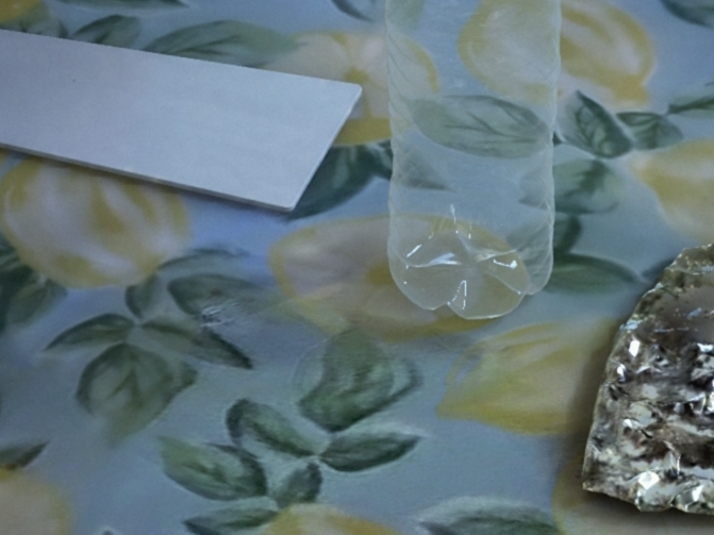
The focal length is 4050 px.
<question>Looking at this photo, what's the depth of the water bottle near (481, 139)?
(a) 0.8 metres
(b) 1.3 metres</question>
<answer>b</answer>
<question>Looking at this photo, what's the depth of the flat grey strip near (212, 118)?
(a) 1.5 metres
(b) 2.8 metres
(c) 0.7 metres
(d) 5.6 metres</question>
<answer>a</answer>
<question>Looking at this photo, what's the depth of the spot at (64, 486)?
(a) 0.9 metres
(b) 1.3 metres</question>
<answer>b</answer>
